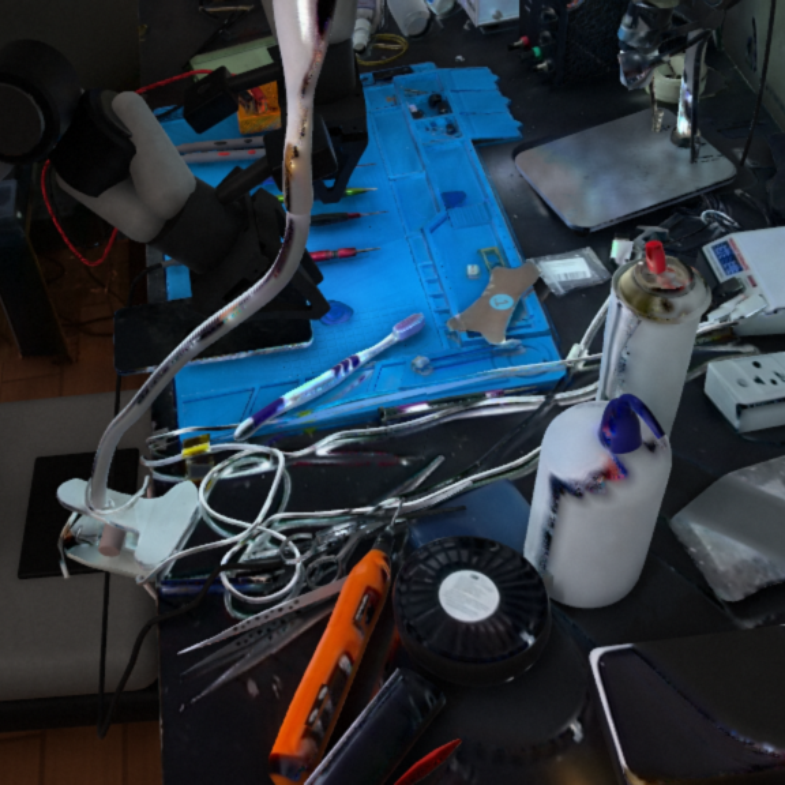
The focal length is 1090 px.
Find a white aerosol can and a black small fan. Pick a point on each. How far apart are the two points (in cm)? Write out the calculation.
White aerosol can: at (667, 316), depth ≈ 62.7 cm
Black small fan: at (484, 633), depth ≈ 64.7 cm
Difference in the image plane ≈ 21.3 cm
Depth difference = 64.7 - 62.7 = 2.0 cm
Distance = √(difference in the image plane² + depth difference²) = √(21.3² + 2.0²) = 21.4 cm
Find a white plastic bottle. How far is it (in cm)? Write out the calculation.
Location: (598, 547)
Opposite edges: (534, 489), (659, 510)
Apparent size = √((659 - 534)² + (510 - 489)²) = 127 px
Real size ≈ 7.2 cm
Distance = focal length × real size / apparent size = 1090 × 7.2 / 127 = 61.8 cm
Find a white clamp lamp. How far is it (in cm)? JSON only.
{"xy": [308, 23], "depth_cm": 62.5}
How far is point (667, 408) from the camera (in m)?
0.69
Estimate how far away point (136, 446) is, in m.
1.54
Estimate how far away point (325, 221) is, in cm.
95.6
